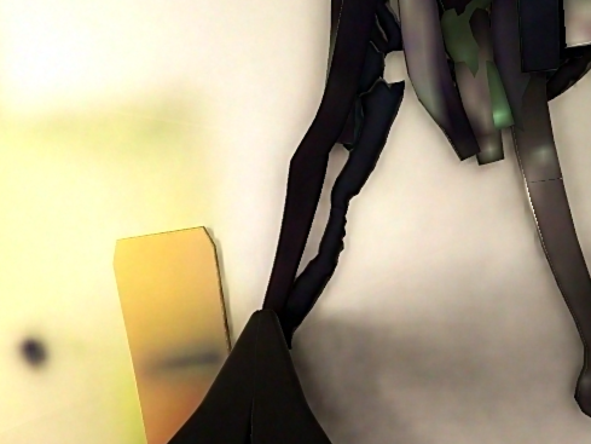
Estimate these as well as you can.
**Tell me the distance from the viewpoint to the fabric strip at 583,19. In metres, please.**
0.085 metres.

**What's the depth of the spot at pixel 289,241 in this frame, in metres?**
0.091 metres.

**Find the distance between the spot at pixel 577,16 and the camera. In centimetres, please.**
8.5 centimetres.

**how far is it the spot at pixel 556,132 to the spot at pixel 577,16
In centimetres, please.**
2.2 centimetres.

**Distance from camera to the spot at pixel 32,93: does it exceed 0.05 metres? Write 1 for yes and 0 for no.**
1

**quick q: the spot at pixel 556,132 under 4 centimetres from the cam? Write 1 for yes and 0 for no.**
0

